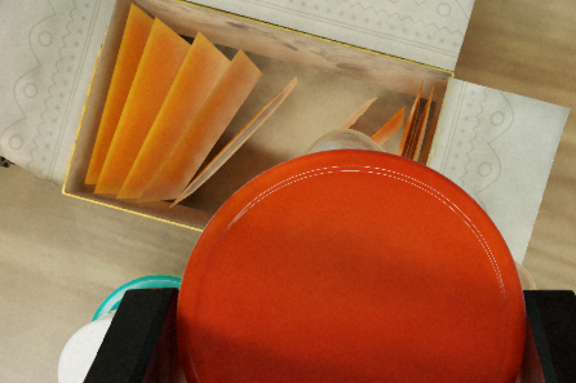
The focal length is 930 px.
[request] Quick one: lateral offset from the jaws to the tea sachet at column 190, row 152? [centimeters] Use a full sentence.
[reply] The TCP must translate sideways to align with the tea sachet at column 190, row 152, by 6.3 cm left.
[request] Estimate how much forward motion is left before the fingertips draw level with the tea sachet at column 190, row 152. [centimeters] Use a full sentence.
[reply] The axial distance from the jaws to the tea sachet at column 190, row 152 is 19.0 cm.
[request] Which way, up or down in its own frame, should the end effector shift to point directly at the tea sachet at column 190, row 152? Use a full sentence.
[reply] In the gripper's frame, pointing straight at the tea sachet at column 190, row 152 requires the gripper to move down.
